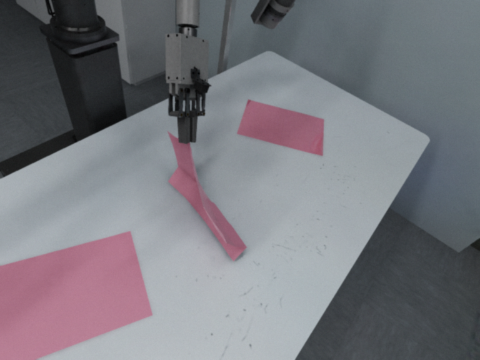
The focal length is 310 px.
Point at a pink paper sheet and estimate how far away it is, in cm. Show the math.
Pixel: (285, 124)
Endpoints: (242, 116), (323, 137)
Size in the image = sqrt((323 - 242)^2 + (137 - 116)^2) = 84 px
True size ≈ 29.8 cm
Depth = focal length * true size / size in the image = 310 * 29.8 / 84 = 110.0 cm
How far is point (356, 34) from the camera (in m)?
1.61
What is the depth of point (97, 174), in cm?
85.1
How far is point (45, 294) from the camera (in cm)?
63.4
